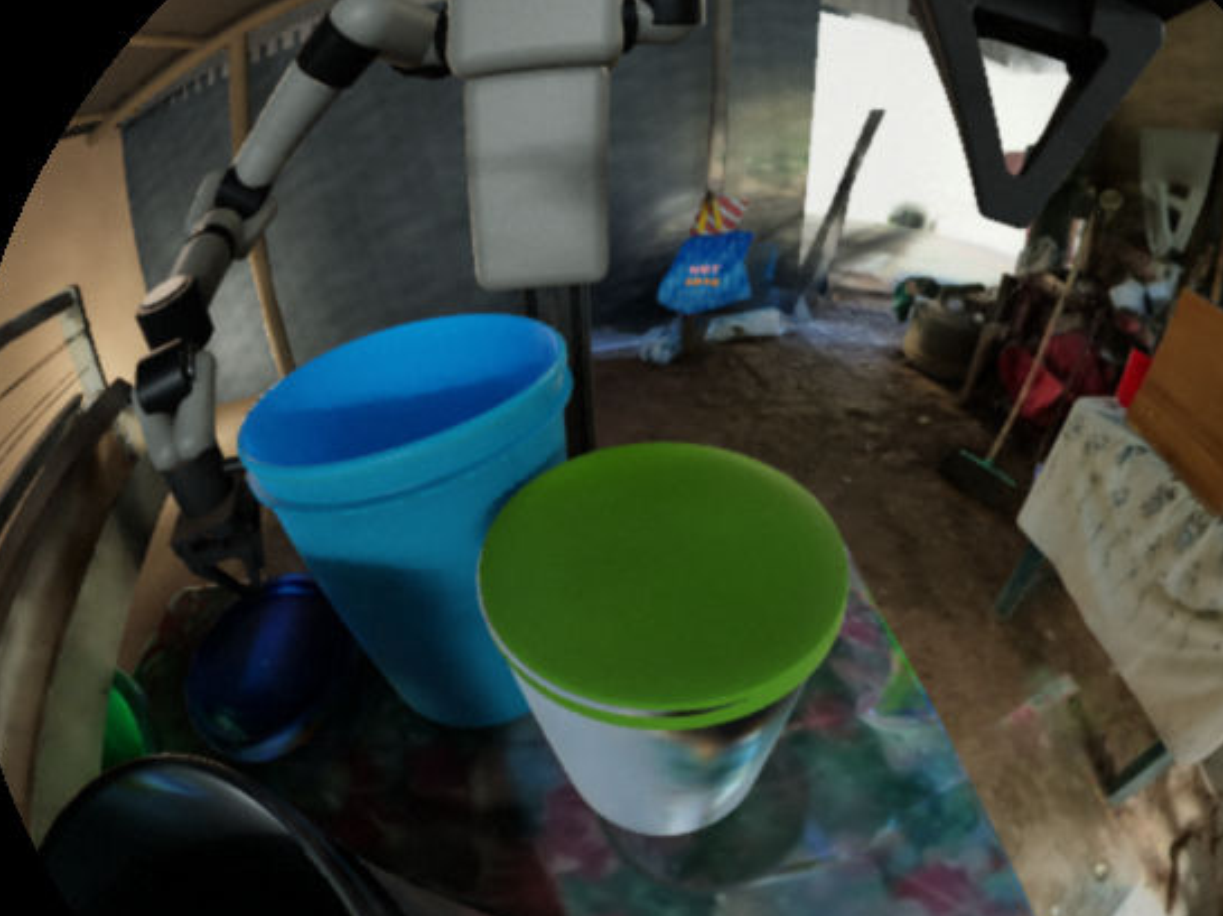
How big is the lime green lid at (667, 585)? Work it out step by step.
True span ≈ 12.5 cm
Edges: (479, 585), (848, 585)
Apparent span = 848 - 479 = 369 px
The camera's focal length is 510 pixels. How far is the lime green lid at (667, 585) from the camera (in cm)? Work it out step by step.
Depth = focal length · true span / apparent span = 510 · 12.5 / 369 = 17.3 cm
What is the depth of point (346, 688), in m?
0.30
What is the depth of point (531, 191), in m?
0.49
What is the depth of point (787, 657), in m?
0.14
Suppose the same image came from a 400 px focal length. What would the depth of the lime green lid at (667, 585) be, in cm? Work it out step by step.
Depth = focal length · true span / apparent span = 400 · 12.5 / 369 = 13.6 cm
